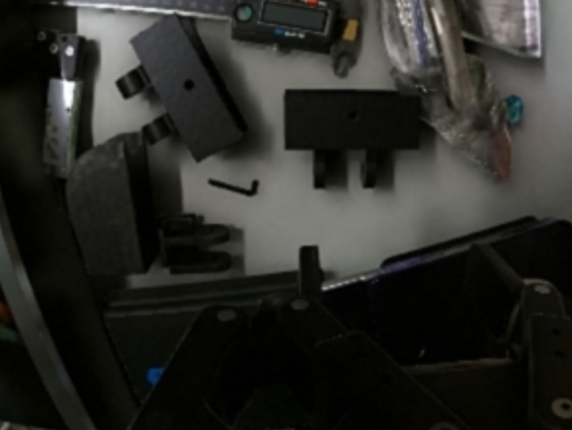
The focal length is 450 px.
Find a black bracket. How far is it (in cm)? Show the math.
Pixel: (317, 117)
Endpoints: (285, 139), (419, 139)
Apparent size = 419 - 285 = 134 px
True size ≈ 7.5 cm
Depth = focal length * true size / apparent size = 450 * 7.5 / 134 = 25.2 cm
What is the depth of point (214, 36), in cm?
25.5
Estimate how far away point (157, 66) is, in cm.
22.5
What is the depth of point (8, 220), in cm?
20.9
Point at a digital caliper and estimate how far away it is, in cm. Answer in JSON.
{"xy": [258, 0], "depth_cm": 24.0}
